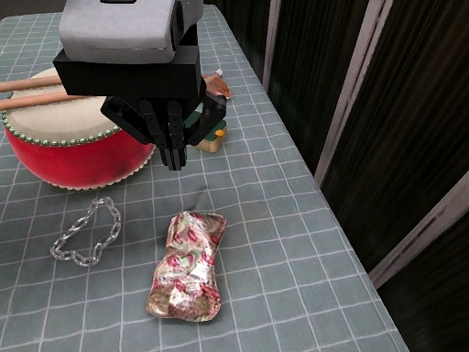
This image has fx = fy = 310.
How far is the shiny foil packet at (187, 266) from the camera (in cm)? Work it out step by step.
Physical span ≈ 14.7 cm
Endpoints: (181, 318), (194, 211)
Span in pixels = √((194 − 181)² + (318 − 211)²) = 108 px
Depth = focal length × physical span ÷ span in pixels = 310 × 14.7 ÷ 108 = 42.2 cm
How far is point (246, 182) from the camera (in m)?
0.557
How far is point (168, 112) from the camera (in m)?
0.292
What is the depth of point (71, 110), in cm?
46.8
